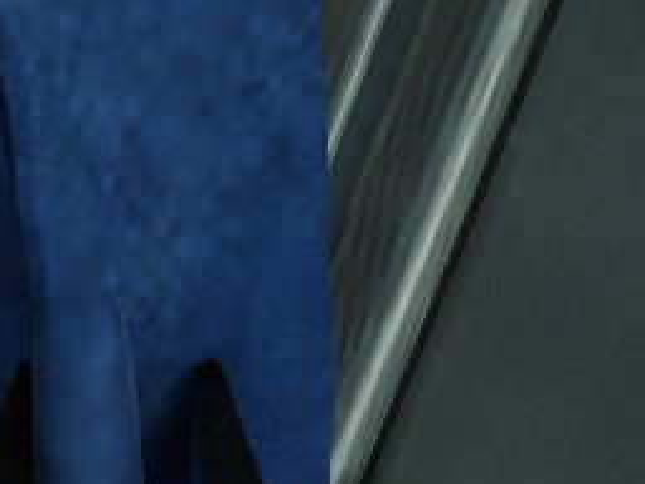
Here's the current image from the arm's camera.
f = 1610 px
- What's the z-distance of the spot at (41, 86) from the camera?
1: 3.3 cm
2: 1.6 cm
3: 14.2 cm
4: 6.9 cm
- 3: 14.2 cm
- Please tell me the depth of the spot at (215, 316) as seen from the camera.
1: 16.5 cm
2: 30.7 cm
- 1: 16.5 cm
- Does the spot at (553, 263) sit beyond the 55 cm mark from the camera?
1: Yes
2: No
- 2: No
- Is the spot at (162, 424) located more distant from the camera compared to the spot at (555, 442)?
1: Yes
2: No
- 2: No
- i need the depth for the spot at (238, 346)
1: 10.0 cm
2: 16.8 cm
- 2: 16.8 cm
